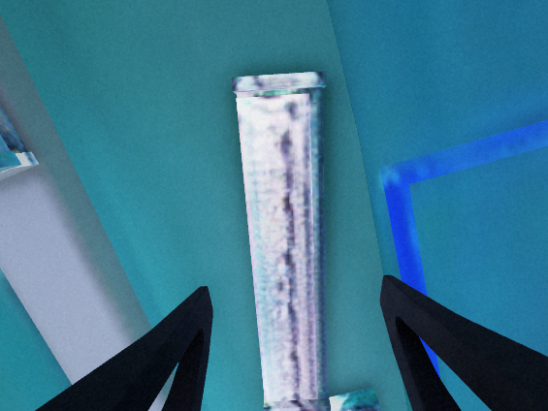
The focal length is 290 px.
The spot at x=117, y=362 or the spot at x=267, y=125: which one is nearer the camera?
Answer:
The spot at x=117, y=362 is closer.
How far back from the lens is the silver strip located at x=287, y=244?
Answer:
About 5.7 inches.
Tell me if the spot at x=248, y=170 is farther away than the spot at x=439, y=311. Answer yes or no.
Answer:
Yes
